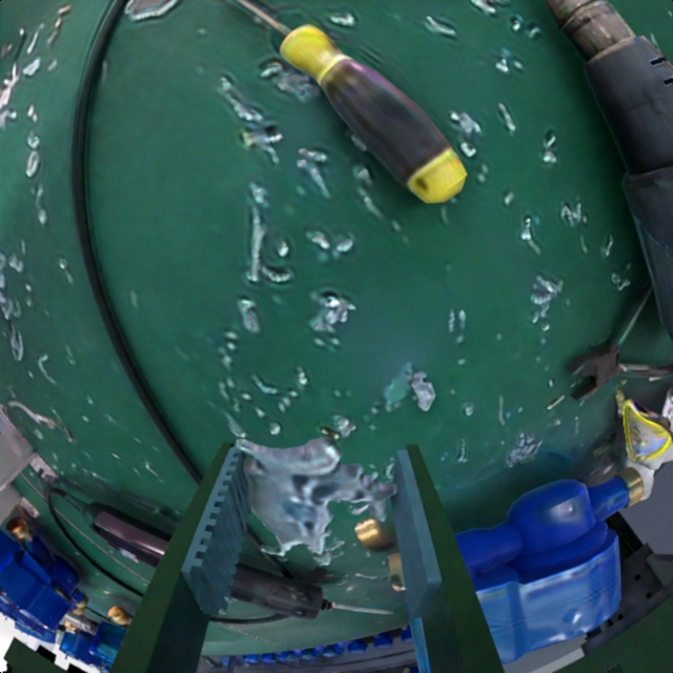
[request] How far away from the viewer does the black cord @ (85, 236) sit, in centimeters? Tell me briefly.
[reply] The distance from the camera to the black cord @ (85, 236) is 13.3cm.
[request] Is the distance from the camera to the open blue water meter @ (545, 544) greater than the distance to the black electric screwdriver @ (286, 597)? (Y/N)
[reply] N.
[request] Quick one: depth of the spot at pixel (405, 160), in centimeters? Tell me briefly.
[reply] The z-distance from the camera to the spot at pixel (405, 160) is 10.7cm.
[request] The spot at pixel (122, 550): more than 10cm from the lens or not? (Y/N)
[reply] Y.
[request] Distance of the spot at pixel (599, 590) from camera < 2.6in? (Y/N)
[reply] N.
